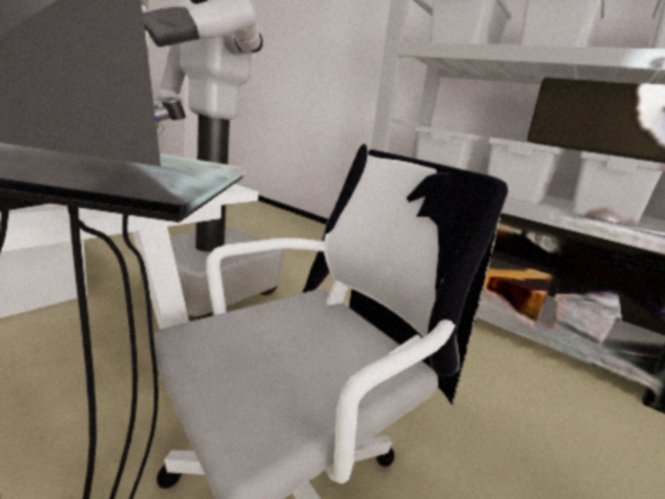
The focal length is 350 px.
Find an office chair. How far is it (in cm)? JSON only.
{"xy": [271, 372], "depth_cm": 67.2}
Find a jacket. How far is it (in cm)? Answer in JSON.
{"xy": [478, 210], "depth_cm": 71.4}
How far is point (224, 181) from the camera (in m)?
0.52
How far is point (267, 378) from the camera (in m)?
0.66
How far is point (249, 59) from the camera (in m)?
1.50
